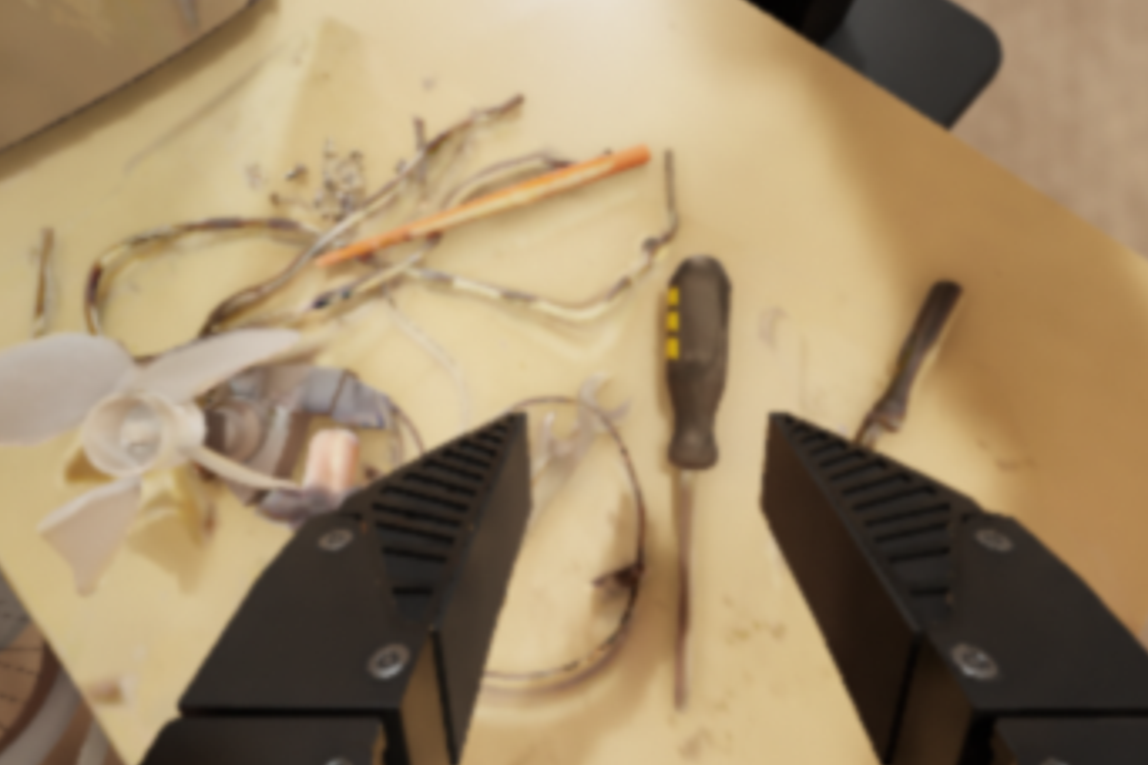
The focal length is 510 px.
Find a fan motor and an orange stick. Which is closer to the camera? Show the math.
Fan motor: pixel (88, 390), depth: about 17.9 cm
Orange stick: pixel (521, 196), depth: about 25.9 cm
Compare the depths: 17.9 < 25.9
Answer: fan motor
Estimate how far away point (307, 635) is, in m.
0.063
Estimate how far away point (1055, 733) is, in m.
0.052
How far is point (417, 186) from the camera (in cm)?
27.0
